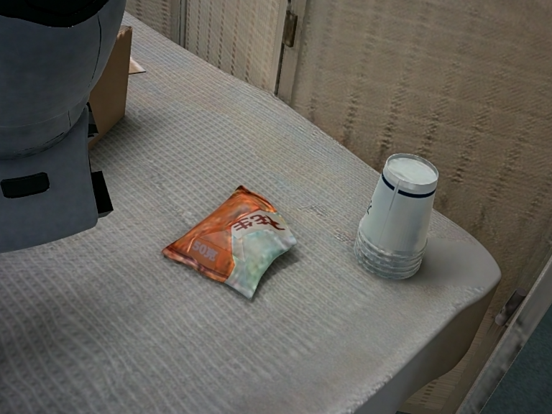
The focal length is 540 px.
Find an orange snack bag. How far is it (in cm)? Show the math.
Position in the image: (234, 260)
Opposite edges: (204, 218), (266, 269)
Span in pixels = sqrt((266 - 204)^2 + (269 - 218)^2) = 80 px
Physical span ≈ 8.3 cm
Depth = focal length * physical span / span in pixels = 540 * 8.3 / 80 = 56.0 cm
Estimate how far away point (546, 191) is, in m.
0.855
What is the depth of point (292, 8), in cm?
72.1
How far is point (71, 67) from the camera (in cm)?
19.4
